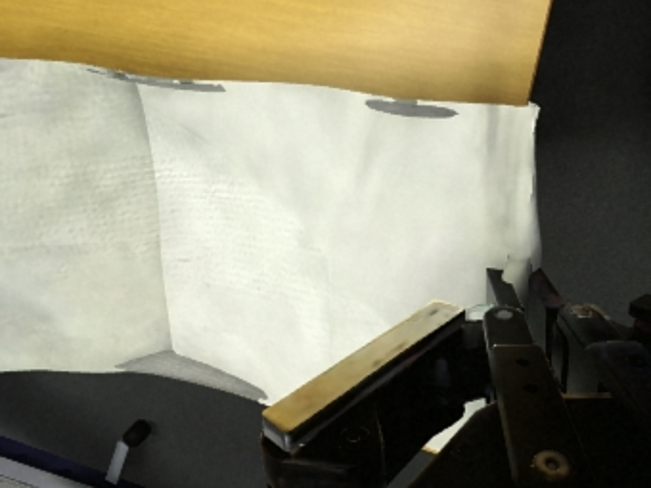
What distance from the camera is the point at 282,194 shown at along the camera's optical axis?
207 mm

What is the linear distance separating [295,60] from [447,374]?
0.582 ft

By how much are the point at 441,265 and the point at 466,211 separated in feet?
0.081

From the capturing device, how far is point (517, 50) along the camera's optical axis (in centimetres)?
18.0

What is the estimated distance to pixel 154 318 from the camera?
277mm

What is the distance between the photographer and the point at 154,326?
280 millimetres

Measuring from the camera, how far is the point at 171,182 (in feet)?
0.804

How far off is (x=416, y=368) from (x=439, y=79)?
5.85 inches

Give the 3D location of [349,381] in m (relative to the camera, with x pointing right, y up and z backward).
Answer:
(0.006, -0.028, -0.093)

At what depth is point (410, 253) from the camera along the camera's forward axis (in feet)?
0.582

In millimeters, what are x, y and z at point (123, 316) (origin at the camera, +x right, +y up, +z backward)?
(-105, -38, -273)

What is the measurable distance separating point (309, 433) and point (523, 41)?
18.0 centimetres

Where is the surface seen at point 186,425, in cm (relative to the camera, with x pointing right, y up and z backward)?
(-46.8, -64.8, -180.1)

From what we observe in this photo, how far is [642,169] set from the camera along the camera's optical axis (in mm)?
779

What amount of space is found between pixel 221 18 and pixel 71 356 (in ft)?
0.672

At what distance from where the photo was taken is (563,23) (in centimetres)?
72.9

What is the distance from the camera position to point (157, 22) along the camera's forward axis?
250 mm
